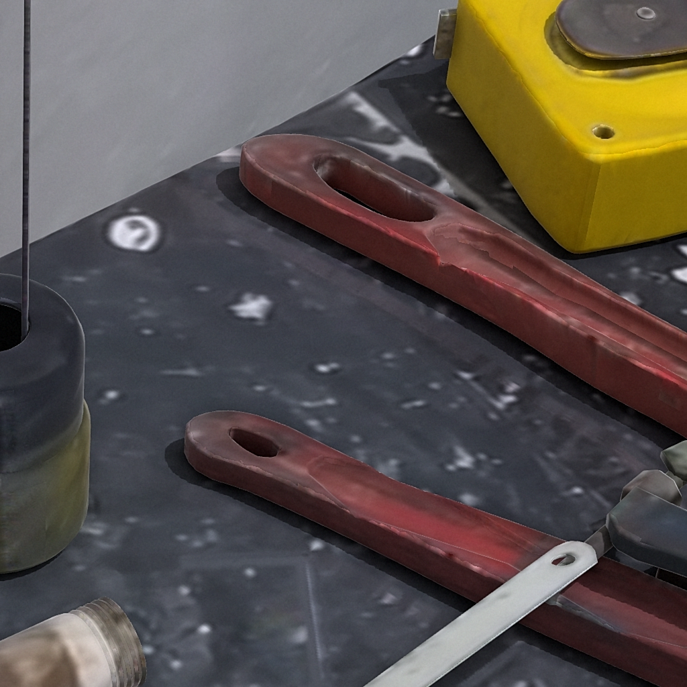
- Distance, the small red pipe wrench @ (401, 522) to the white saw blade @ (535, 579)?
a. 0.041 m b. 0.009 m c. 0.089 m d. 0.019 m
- a. 0.041 m
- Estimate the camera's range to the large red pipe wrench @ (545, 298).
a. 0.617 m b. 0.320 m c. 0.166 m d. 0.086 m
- a. 0.617 m
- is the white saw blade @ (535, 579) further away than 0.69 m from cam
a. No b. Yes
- a. No
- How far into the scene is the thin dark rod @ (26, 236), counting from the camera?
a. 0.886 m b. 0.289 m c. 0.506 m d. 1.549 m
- c. 0.506 m
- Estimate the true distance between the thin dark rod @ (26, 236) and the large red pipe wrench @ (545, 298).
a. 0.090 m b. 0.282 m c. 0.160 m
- c. 0.160 m
